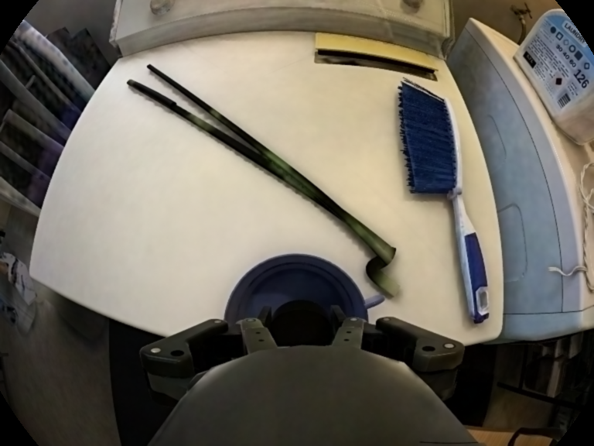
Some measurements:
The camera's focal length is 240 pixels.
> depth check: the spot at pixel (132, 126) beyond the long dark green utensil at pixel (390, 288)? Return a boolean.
true
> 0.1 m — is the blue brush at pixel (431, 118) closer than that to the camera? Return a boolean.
false
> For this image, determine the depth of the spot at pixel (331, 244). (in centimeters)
22.4 cm or so.
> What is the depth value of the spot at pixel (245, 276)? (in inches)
I'd estimate 6.4 in.
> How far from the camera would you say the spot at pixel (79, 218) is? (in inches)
It's 9.0 in away.
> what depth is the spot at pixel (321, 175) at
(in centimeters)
Somewhere near 24.4 cm.
